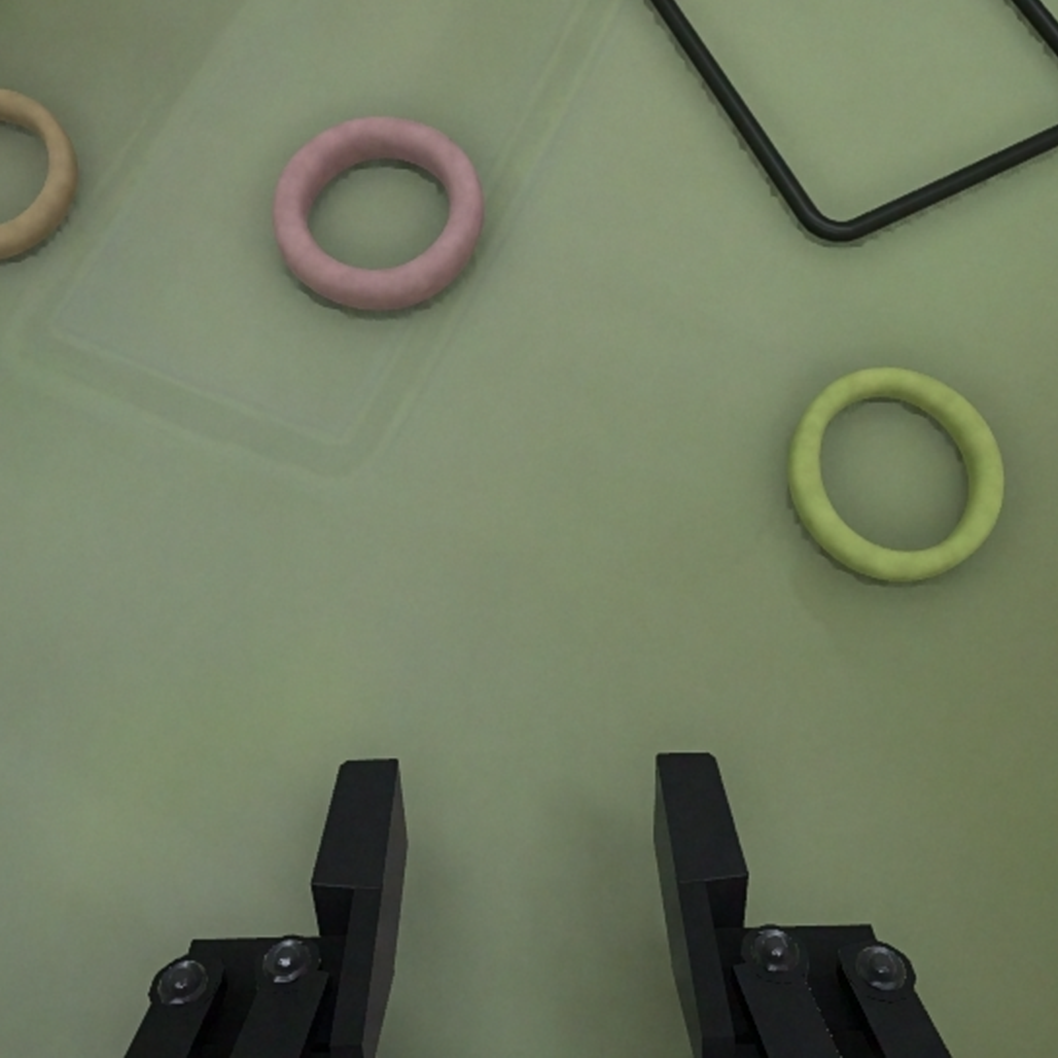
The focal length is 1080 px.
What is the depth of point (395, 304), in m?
0.208
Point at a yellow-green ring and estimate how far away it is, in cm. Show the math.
Pixel: (985, 518)
Edges: (816, 395), (973, 552)
Size in pixels = √((973 - 816)² + (552 - 395)²) = 222 px
True size ≈ 3.8 cm
Distance = focal length · true size / size in pixels = 1080 · 3.8 / 222 = 18.5 cm
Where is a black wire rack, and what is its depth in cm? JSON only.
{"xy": [881, 212], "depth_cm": 21.4}
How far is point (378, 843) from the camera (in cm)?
12.3
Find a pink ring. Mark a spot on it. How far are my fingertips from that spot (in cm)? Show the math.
Where the fingertips would meet: at (529, 812), depth ≈ 13.7 cm
Pink ring: at (409, 142), depth ≈ 21.7 cm
Ahead = object depth - fingertip depth = 21.7 - 13.7 = 8.0 cm
Right of the fingertips ≈ -2.3 cm
Down from the fingertips ≈ -10.7 cm
Straight-line distance = √(ahead² + right² + down²) = √(8.0² + (-2.3)² + (-10.7)²) = 13.6 cm
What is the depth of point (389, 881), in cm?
12.4
